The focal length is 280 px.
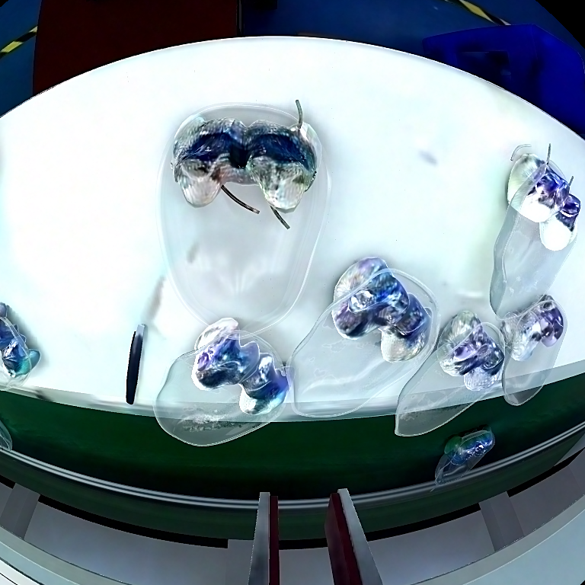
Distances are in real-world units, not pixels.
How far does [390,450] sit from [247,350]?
305 millimetres

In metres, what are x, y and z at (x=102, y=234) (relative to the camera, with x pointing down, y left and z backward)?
(-0.050, 0.154, -0.192)

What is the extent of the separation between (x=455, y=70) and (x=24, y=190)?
14.69 inches

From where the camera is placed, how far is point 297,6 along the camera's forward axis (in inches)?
23.16

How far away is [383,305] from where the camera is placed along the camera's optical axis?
0.20 m

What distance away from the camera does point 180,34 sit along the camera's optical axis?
38.9cm

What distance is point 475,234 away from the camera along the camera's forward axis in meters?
0.21

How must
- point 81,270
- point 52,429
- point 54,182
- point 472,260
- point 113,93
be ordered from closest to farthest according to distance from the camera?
point 113,93 → point 54,182 → point 81,270 → point 472,260 → point 52,429

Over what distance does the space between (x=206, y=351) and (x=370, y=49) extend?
0.26 meters

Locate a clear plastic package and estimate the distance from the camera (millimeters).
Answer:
[212, 236], 199 millimeters

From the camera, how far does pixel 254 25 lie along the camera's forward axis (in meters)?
0.62

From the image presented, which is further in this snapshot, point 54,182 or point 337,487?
point 337,487

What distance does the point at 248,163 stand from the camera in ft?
0.48

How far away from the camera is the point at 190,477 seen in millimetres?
382

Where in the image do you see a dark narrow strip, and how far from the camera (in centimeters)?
(138,336), 23.3 centimeters

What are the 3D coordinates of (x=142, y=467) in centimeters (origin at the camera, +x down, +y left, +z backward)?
(29.6, 25.3, -36.8)

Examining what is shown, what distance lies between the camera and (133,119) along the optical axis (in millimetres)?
155

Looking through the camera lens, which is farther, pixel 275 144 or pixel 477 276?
pixel 477 276

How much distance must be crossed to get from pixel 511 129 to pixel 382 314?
8.16 inches
